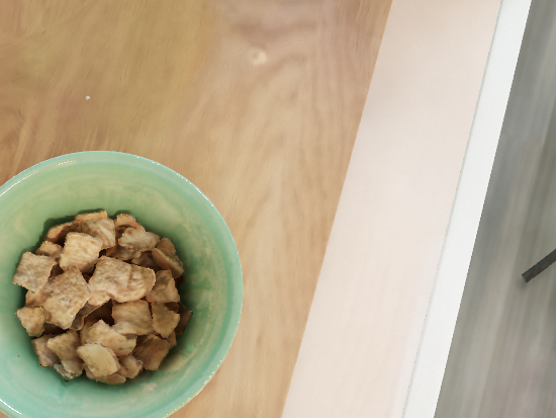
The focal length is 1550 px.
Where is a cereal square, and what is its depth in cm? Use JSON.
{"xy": [67, 303], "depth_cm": 87.7}
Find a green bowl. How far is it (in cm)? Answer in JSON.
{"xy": [29, 192], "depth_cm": 84.8}
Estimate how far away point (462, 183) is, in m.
0.997
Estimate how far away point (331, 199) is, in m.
0.943
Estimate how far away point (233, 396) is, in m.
0.915
